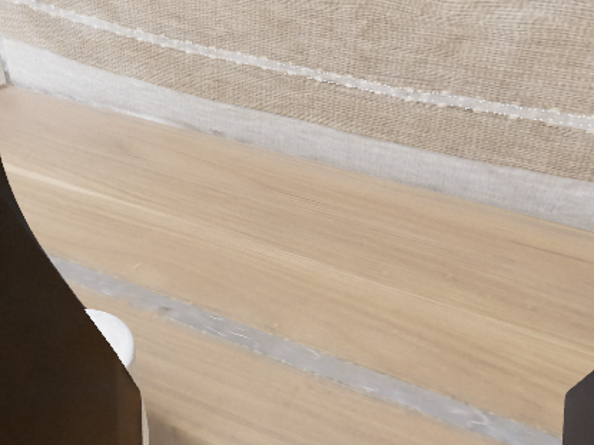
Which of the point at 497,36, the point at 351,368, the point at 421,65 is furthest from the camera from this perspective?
the point at 421,65

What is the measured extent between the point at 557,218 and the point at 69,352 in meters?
0.525

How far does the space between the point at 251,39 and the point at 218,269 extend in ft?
0.846

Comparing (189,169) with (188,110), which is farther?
(188,110)

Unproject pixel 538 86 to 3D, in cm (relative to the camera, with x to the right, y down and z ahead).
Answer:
(20.3, -11.4, 46.7)

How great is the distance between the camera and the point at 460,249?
46.6 centimetres

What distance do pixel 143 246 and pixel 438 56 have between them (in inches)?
11.89

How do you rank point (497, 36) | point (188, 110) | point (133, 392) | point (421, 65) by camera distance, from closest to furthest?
point (133, 392) → point (497, 36) → point (421, 65) → point (188, 110)

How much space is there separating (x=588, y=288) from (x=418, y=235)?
0.446 feet

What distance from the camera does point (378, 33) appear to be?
0.499 meters

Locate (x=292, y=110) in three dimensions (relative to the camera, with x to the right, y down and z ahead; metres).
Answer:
(-0.005, -0.116, 0.573)

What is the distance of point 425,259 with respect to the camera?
450 mm

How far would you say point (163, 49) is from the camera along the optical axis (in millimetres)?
599

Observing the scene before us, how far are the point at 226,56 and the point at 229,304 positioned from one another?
0.976ft

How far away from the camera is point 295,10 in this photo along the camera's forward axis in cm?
52.0

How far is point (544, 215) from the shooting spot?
52.1 centimetres

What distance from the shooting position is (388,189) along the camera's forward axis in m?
0.548

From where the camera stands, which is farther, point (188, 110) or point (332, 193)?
point (188, 110)

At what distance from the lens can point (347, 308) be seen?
15.45 inches

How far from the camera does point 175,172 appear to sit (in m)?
0.549

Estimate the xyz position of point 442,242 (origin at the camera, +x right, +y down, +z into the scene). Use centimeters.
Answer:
(12.5, 1.7, 47.4)

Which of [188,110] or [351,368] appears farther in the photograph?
[188,110]

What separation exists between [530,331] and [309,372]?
16.2 centimetres
